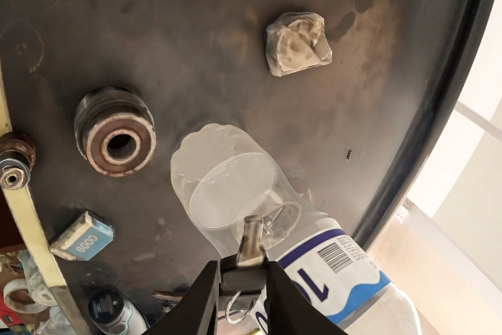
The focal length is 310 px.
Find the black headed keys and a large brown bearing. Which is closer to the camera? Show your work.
Black headed keys: at (248, 265), depth ≈ 10.0 cm
Large brown bearing: at (144, 148), depth ≈ 18.9 cm
Depths: 10.0 < 18.9
Answer: black headed keys
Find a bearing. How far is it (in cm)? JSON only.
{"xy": [14, 135], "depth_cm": 16.6}
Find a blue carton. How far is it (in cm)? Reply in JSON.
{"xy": [69, 242], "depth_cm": 23.1}
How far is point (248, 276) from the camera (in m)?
0.106
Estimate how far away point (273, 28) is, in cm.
22.1
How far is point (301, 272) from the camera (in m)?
0.148
